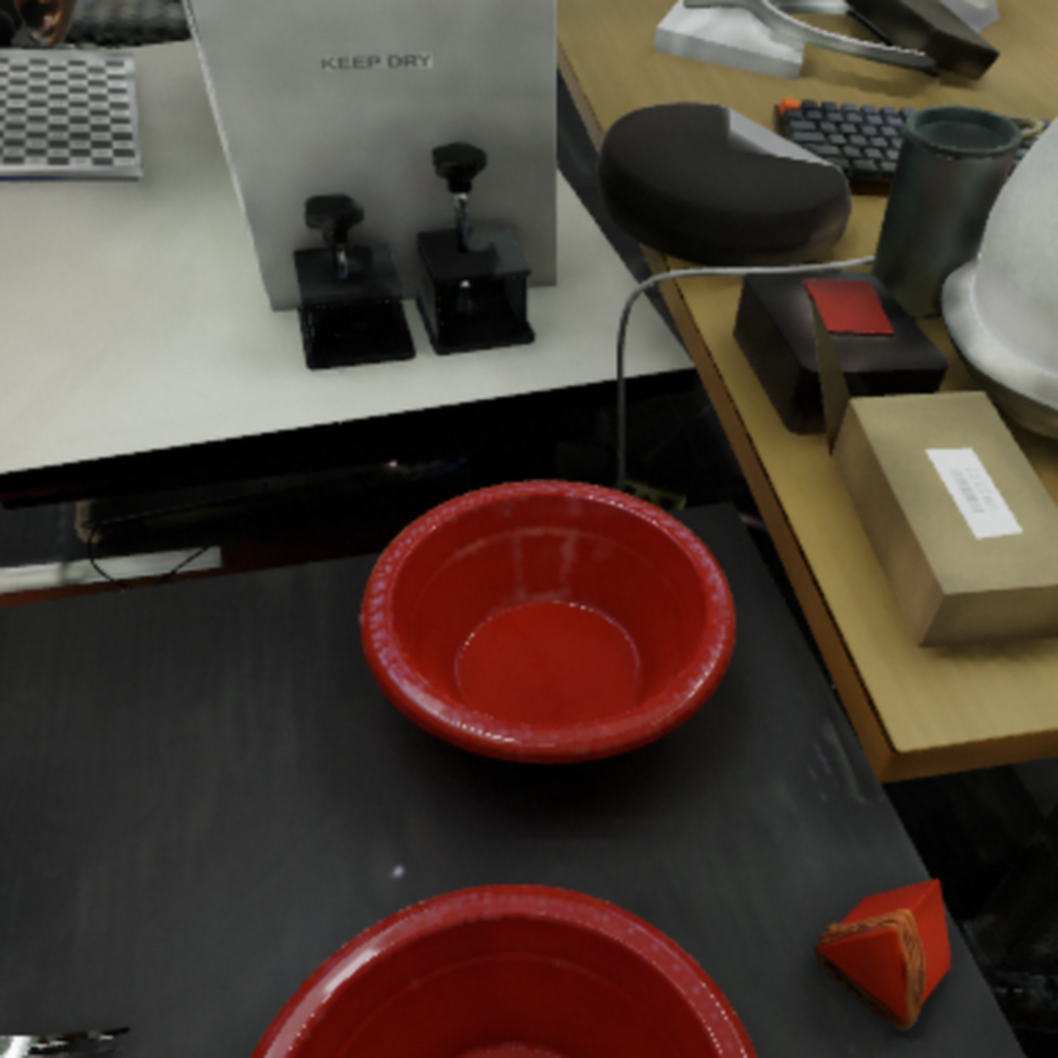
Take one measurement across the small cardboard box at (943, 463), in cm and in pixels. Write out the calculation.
Real span: about 10.0 cm
Edge pixels: (858, 517), (1005, 424)
Span in the image = sqrt((1005 - 858)^2 + (517 - 424)^2) = 174 px
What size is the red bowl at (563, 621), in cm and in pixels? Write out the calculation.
Real span: about 17.3 cm
Edge pixels: (360, 622), (734, 622)
Span in the image = 734 - 360 = 374 px
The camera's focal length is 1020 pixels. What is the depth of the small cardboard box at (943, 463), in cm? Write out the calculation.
Distance from the camera = focal length * real span / span in the image = 1020 * 10.0 / 174 = 58.6 cm
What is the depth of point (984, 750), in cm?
48.5
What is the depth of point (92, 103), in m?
1.132
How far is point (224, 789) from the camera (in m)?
0.458
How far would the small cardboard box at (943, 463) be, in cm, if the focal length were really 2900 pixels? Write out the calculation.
Distance from the camera = focal length * real span / span in the image = 2900 * 10.0 / 174 = 166.7 cm
